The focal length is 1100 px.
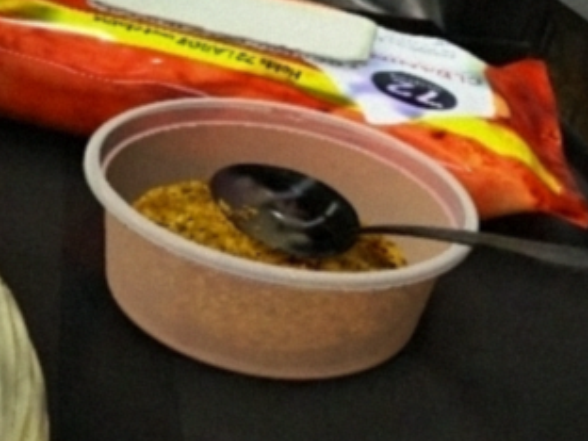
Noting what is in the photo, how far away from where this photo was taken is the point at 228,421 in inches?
11.12

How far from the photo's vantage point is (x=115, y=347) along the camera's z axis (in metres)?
0.302

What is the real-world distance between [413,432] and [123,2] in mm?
209

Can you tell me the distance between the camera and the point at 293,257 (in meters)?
0.342

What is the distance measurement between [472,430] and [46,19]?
20.9 centimetres

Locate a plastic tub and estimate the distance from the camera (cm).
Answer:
[355, 310], 29.2 cm

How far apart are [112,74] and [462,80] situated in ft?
0.449

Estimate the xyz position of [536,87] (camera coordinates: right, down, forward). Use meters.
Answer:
(0.108, -0.059, 0.486)

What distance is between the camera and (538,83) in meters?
0.488

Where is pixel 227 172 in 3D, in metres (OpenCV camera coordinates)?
(-0.022, -0.016, 0.366)

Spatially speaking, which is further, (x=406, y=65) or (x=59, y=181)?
(x=406, y=65)

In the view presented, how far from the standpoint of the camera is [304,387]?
30.1 cm

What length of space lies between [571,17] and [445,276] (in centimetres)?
27.7

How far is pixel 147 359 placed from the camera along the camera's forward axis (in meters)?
0.300

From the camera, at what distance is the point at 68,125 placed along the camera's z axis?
15.36 inches

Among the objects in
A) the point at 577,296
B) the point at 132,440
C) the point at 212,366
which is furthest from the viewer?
the point at 577,296

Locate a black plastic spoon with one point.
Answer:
(315, 212)

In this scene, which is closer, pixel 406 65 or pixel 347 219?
pixel 347 219

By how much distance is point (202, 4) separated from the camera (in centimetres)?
43.2
